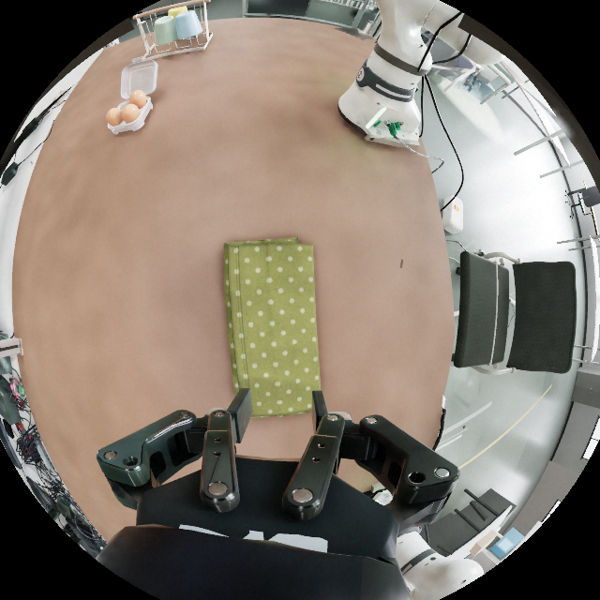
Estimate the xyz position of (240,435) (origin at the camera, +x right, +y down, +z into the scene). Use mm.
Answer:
(-34, 78, 113)

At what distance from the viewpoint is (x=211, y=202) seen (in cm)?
37.5

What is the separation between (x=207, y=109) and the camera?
14.40 inches

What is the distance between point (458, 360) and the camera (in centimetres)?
77.9

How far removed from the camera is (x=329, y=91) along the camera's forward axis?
42.0 cm

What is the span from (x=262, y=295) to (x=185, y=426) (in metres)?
0.295

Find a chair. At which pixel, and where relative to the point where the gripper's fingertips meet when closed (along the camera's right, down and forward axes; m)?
(486, 281), offset (0.877, -0.157, 0.659)

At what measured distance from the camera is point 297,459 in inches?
2.97

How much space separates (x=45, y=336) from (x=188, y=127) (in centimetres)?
59.7

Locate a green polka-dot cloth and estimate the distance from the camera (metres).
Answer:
(264, 280), 0.375 metres

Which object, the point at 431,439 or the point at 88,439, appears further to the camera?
the point at 431,439

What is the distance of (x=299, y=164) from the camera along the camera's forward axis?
1.330ft

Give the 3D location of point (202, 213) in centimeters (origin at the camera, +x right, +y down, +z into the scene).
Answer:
(-18.0, -16.0, 37.2)

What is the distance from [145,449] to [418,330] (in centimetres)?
50.8

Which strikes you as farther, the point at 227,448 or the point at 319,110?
the point at 319,110

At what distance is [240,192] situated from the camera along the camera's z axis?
0.385 m

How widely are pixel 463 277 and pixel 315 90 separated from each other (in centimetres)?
88.9

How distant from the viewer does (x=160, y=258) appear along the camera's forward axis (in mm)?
358

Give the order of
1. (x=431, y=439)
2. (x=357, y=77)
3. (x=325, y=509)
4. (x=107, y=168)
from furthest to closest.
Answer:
(x=431, y=439) > (x=107, y=168) > (x=357, y=77) > (x=325, y=509)
